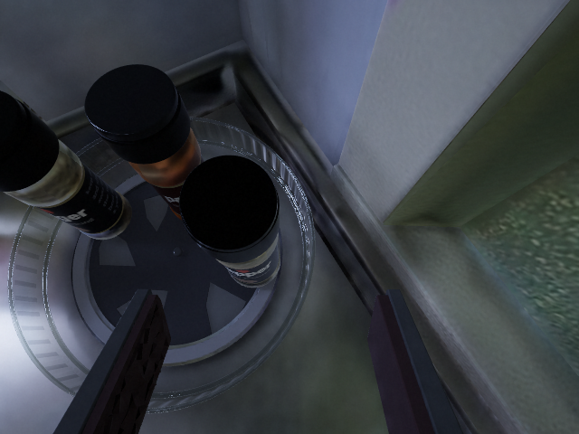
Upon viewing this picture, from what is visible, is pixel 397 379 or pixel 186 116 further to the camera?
pixel 186 116

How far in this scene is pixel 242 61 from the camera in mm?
267

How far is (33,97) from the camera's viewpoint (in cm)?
22.5

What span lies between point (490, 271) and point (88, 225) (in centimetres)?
25.1

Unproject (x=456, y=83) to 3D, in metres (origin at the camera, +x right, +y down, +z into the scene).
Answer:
(0.052, -0.041, 0.102)

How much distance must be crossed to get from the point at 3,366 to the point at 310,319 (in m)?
0.212

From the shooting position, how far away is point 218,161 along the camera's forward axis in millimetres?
137

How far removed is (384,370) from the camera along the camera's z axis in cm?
7.9

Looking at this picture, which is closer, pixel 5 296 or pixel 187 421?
pixel 187 421

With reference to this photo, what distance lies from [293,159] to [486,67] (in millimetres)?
158

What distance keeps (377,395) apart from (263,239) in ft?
0.511

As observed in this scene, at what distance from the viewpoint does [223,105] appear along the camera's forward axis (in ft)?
0.977

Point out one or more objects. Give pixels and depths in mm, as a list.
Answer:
- small orange spice jar (144, 97): 145 mm

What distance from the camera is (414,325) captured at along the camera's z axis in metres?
0.078

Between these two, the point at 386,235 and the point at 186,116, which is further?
the point at 386,235

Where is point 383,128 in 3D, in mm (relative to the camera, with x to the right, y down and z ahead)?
(43, -40, 149)

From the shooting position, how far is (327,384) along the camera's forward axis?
0.725 ft

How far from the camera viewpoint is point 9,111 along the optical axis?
0.145 meters
